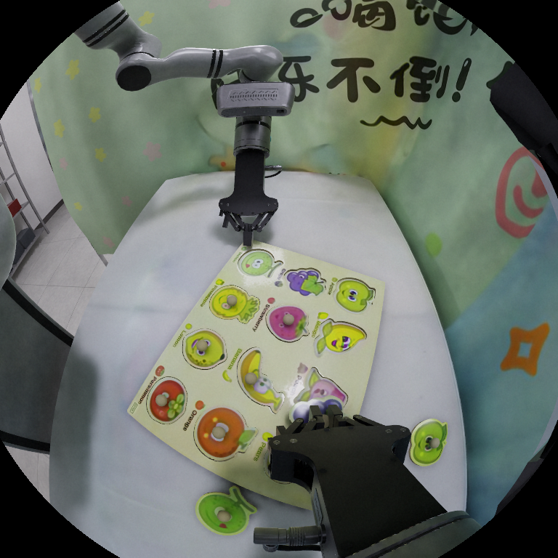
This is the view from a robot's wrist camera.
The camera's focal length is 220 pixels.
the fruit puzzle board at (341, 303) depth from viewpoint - 10.9 inches
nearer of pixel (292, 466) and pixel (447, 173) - pixel (292, 466)
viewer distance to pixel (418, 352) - 9.2 inches
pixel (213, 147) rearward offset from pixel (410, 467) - 12.4 inches
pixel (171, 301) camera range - 10.8 inches
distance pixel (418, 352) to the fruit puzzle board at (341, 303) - 4.8 inches
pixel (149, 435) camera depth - 6.5 inches
